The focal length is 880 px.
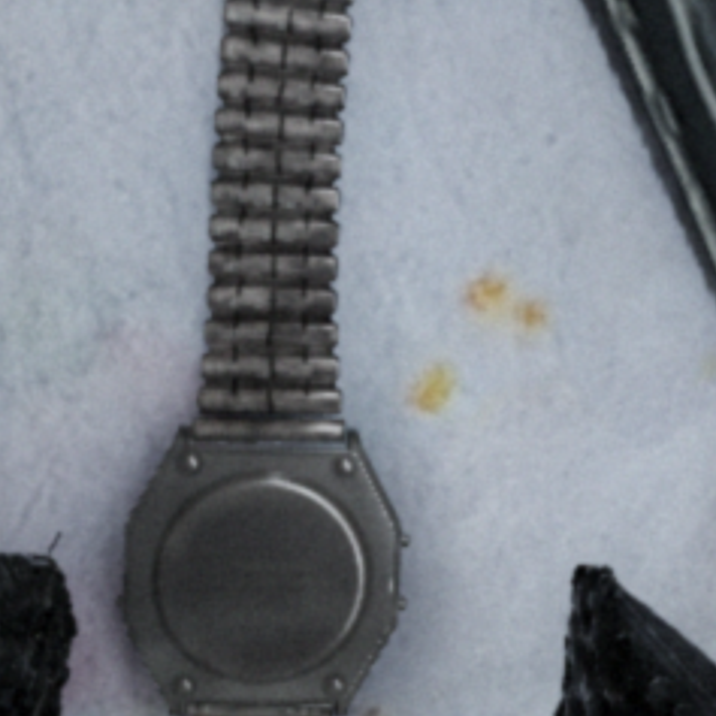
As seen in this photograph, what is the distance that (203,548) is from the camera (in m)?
0.11

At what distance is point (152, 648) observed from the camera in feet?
0.36

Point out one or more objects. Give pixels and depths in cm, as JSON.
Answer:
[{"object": "silver wristwatch", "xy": [303, 572], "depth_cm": 10.9}]

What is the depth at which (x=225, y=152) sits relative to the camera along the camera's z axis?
0.11 metres

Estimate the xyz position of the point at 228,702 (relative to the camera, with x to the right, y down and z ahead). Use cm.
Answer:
(-1.6, 4.4, 11.3)

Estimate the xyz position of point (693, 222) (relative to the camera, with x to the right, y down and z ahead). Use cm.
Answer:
(4.4, -1.8, 11.5)

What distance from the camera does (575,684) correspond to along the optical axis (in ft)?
0.30

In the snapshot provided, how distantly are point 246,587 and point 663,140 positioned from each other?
0.08 metres

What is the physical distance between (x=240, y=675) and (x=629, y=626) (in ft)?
0.17

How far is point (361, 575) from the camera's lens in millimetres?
110

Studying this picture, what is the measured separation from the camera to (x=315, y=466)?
10.9cm

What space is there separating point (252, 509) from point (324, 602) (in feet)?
0.05

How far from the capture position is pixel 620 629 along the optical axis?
0.08m

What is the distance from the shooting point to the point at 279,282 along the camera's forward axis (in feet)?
0.37
